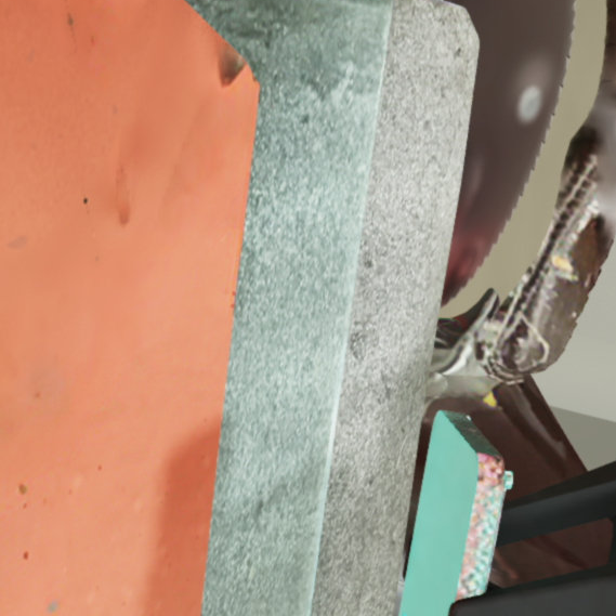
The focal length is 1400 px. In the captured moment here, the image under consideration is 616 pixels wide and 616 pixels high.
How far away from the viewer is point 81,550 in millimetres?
356

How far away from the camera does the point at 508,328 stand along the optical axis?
0.912 meters

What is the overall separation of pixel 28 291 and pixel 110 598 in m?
0.099

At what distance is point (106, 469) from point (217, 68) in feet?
0.354

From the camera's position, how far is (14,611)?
33.6 cm

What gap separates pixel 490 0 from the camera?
126.0 cm

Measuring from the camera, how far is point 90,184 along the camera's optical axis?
1.083ft

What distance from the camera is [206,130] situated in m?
0.367

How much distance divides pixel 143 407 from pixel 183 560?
0.190 ft

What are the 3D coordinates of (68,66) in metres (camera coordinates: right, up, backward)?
(-0.054, 0.054, -0.315)

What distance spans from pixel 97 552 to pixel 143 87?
0.121 m

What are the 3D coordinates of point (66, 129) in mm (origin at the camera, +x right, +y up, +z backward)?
(-55, 41, -319)

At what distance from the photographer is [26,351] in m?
0.321

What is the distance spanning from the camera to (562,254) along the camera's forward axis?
3.036 ft

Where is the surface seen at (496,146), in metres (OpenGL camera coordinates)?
(0.175, 0.150, -1.330)

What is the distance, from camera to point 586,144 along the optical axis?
37.84 inches
